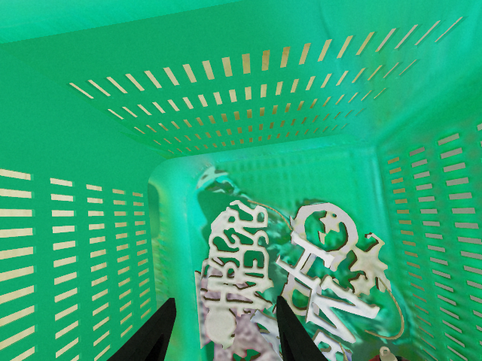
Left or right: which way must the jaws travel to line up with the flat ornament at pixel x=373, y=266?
Going by the photo, right.
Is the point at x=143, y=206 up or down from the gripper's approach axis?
Move up.
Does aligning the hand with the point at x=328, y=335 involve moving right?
yes
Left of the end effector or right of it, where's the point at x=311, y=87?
Should be right.
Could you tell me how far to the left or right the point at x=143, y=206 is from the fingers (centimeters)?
From here, 7.3 centimeters to the left.
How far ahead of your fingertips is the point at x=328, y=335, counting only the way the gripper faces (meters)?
It's 0.016 meters.
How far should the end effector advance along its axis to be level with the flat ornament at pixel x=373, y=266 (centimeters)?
2.7 centimeters from the fingertips.
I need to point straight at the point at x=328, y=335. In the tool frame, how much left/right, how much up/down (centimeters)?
The gripper should go 8.1 centimeters to the right and 5.4 centimeters down.
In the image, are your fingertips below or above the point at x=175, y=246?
The fingertips appear below the point at x=175, y=246 in the image.
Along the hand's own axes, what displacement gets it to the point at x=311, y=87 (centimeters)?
In the end effector's own frame, reaching the point at x=311, y=87 takes a move of 4.7 centimeters to the right, 12.6 centimeters up and 1.8 centimeters forward.
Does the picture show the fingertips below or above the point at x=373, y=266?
The fingertips appear below the point at x=373, y=266 in the picture.
